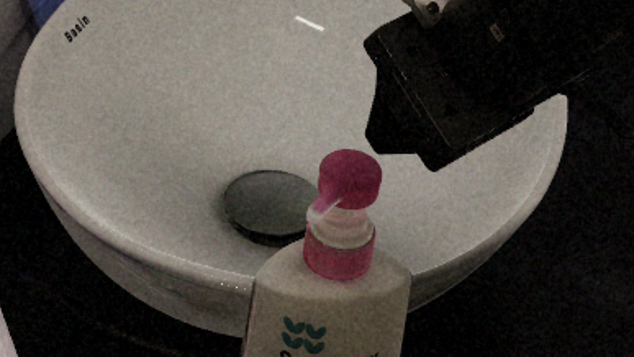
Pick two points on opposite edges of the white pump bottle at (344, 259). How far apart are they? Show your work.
Real size ≈ 6.9 cm
Opposite edges: (280, 250), (409, 270)
Size in the image = √((409 - 280)² + (270 - 250)²) = 131 px
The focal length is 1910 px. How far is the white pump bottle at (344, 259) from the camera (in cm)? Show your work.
Distance from the camera = focal length · real size / size in the image = 1910 · 6.9 / 131 = 100.6 cm
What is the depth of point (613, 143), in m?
1.40
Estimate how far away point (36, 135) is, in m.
1.16
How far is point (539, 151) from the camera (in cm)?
120.7
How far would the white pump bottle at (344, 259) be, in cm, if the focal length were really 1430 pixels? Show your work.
Distance from the camera = focal length · real size / size in the image = 1430 · 6.9 / 131 = 75.3 cm
